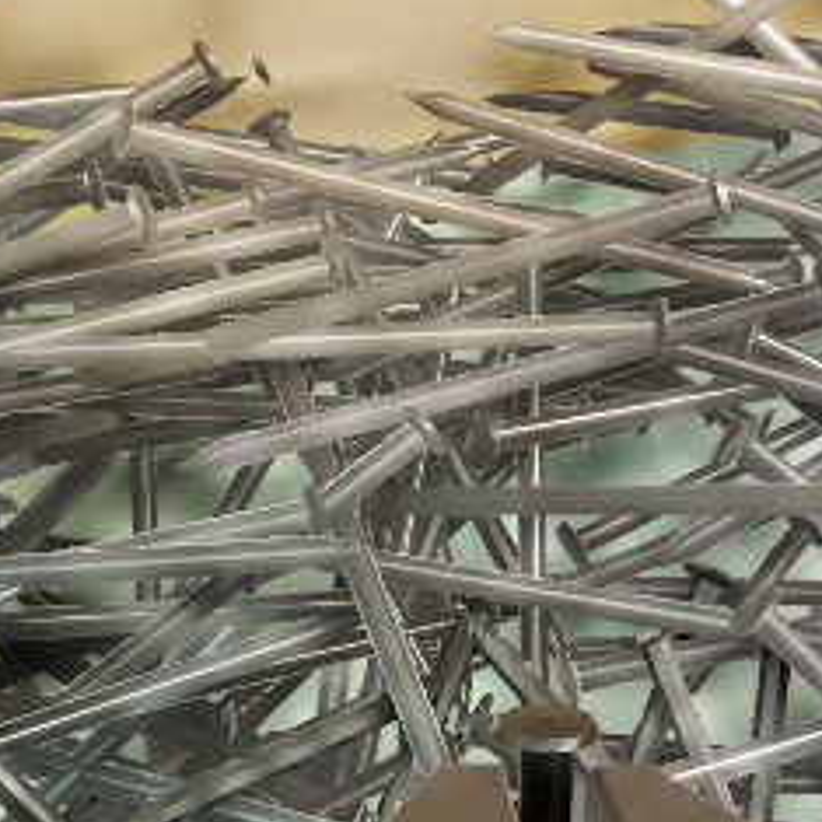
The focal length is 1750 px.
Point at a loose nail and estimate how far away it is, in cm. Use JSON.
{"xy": [271, 438], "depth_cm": 18.3}
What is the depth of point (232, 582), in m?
0.178
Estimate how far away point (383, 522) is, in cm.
19.7
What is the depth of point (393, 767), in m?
0.184
